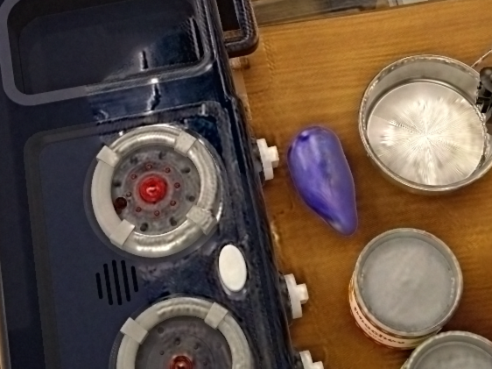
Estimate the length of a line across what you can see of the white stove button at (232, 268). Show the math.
Actual size ≈ 3.0 cm
Edge pixels: (227, 244), (237, 291)
Size in pixels = √((237 - 227)² + (291 - 244)²) = 48 px
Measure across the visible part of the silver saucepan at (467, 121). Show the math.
Actual size ≈ 8.6 cm
Edge pixels: (448, 57), (484, 175)
Size in pixels = √((484 - 448)² + (175 - 57)²) = 123 px
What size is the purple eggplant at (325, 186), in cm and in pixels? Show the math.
Actual size ≈ 7.5 cm
Edge pixels: (304, 128), (343, 235)
Size in pixels = √((343 - 304)² + (235 - 128)²) = 114 px
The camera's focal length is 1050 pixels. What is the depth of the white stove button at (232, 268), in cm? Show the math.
Distance = focal length × actual size / size in pixels = 1050 × 3.0 / 48 = 65.6 cm
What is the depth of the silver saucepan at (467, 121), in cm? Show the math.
Distance = focal length × actual size / size in pixels = 1050 × 8.6 / 123 = 73.4 cm
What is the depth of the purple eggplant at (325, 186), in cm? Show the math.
Distance = focal length × actual size / size in pixels = 1050 × 7.5 / 114 = 69.1 cm
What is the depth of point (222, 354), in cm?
63.9
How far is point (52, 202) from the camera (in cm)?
68.2
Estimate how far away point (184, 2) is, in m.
0.767
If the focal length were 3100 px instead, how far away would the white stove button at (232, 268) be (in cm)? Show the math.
Distance = focal length × actual size / size in pixels = 3100 × 3.0 / 48 = 193.8 cm
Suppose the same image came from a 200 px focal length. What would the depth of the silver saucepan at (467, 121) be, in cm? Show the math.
Distance = focal length × actual size / size in pixels = 200 × 8.6 / 123 = 14.0 cm
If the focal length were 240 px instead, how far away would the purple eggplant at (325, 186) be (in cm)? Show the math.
Distance = focal length × actual size / size in pixels = 240 × 7.5 / 114 = 15.8 cm
